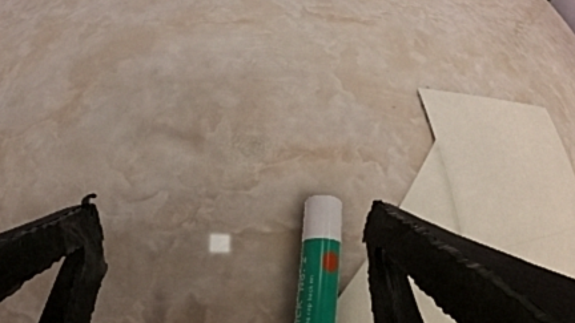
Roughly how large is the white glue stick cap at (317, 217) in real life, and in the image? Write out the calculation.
True size ≈ 1.8 cm
Edge pixels: (304, 217), (340, 218)
Size in the image = √((340 − 304)² + (218 − 217)²) = 36 px
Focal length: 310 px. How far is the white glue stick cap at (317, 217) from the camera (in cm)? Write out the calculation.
Depth = focal length × true size ÷ size in the image = 310 × 1.8 ÷ 36 = 15.5 cm
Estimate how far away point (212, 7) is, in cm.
25.0
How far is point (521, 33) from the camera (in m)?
0.301
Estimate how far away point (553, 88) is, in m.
0.250
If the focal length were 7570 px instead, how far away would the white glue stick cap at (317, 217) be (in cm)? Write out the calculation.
Depth = focal length × true size ÷ size in the image = 7570 × 1.8 ÷ 36 = 378.5 cm
